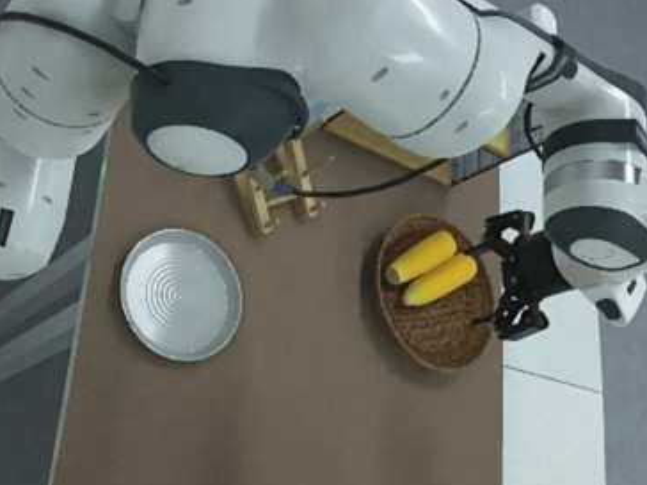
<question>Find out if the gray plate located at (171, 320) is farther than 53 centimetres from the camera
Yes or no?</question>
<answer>Yes</answer>
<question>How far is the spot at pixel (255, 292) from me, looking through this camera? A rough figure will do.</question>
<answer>124 centimetres</answer>
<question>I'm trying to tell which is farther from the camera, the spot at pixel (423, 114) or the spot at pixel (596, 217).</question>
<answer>The spot at pixel (596, 217)</answer>
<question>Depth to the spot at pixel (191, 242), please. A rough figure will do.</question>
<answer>119 centimetres</answer>
